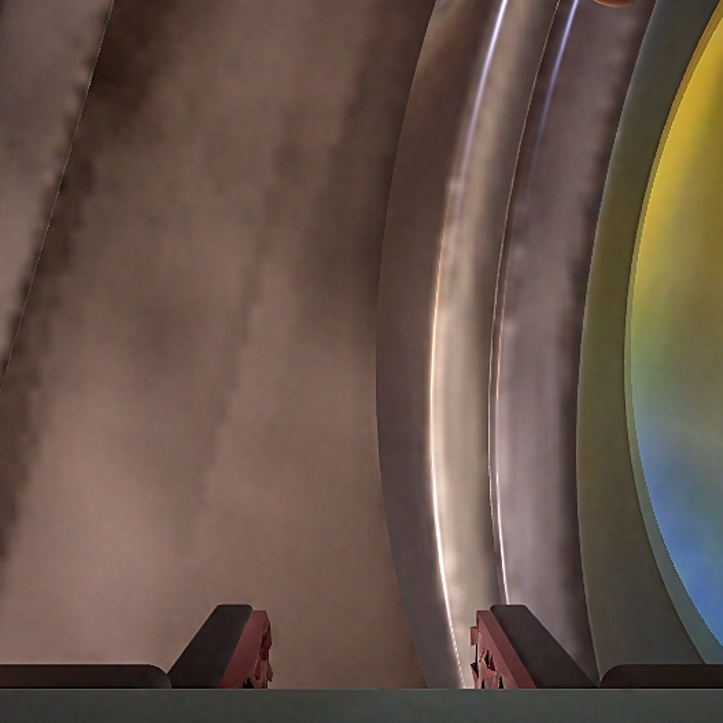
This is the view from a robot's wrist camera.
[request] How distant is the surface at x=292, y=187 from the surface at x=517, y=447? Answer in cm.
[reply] 10.6 cm
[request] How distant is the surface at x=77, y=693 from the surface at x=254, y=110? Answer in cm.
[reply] 25.8 cm
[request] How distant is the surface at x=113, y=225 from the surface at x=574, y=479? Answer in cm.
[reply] 15.1 cm
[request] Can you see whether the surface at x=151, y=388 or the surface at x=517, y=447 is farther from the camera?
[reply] the surface at x=151, y=388
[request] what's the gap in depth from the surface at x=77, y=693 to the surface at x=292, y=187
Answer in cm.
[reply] 24.6 cm
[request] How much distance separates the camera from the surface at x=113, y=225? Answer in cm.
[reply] 30.3 cm
